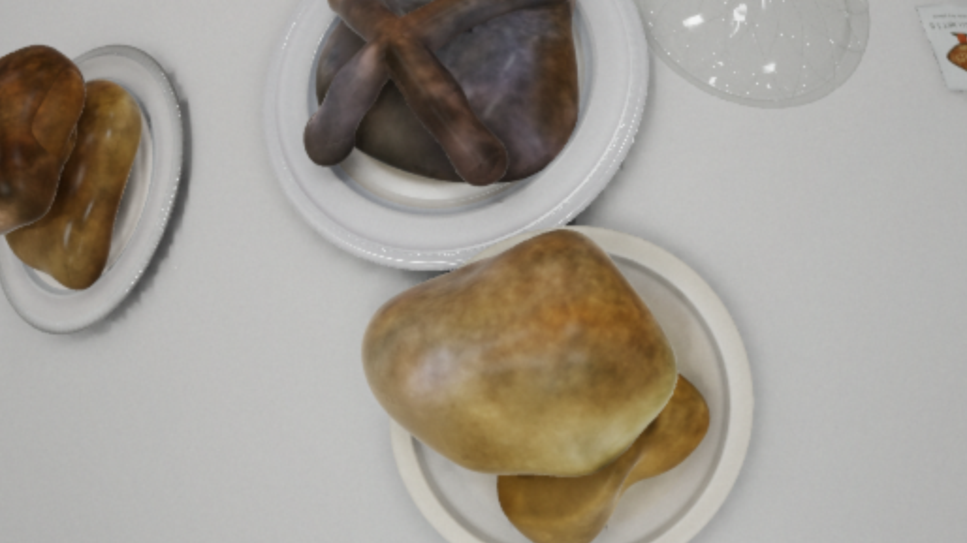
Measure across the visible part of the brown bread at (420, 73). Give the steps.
True size ≈ 12.1 cm
Edge pixels: (316, 76), (577, 70)
Size in the image = √((577 - 316)² + (76 - 70)²) = 261 px
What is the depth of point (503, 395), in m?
0.171
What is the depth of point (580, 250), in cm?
18.6
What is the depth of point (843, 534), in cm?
18.6
